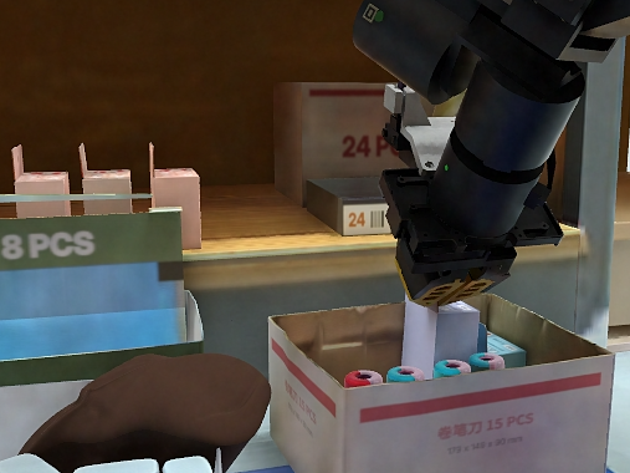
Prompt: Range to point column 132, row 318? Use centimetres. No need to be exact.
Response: 59

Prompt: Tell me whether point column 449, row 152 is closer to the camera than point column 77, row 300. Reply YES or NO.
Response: YES

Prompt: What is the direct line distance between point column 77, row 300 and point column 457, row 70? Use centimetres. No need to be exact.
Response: 31

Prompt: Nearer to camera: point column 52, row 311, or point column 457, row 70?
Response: point column 457, row 70

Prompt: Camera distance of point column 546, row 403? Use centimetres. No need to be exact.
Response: 48

